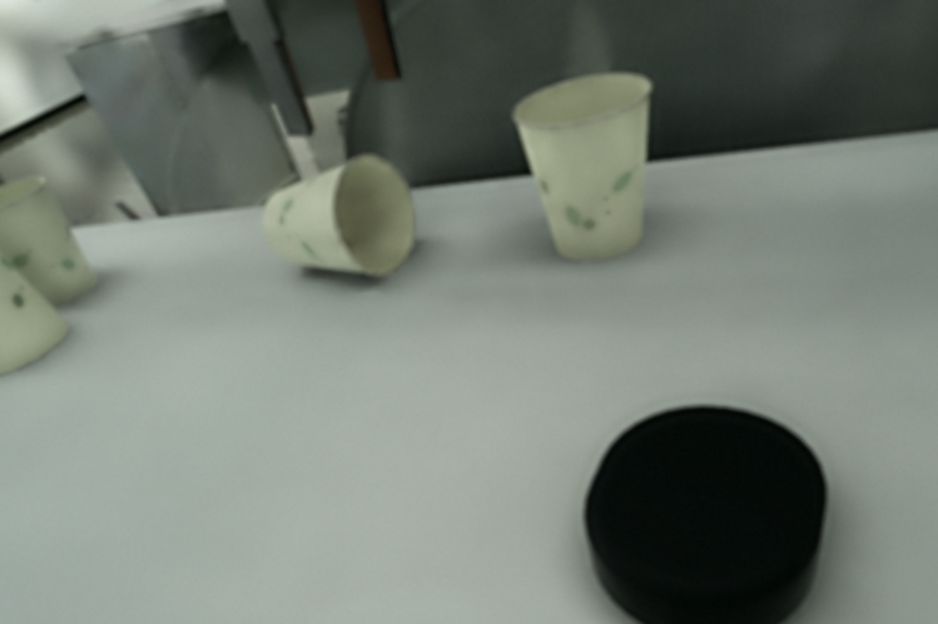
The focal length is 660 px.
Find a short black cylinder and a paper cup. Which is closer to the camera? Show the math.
Short black cylinder: pixel (753, 507), depth ~ 19.9 cm
Paper cup: pixel (331, 232), depth ~ 40.0 cm
Compare the depths: 19.9 < 40.0
Closer to the camera: short black cylinder
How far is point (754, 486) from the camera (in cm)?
20.5
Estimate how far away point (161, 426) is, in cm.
36.1
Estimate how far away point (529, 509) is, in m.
0.256
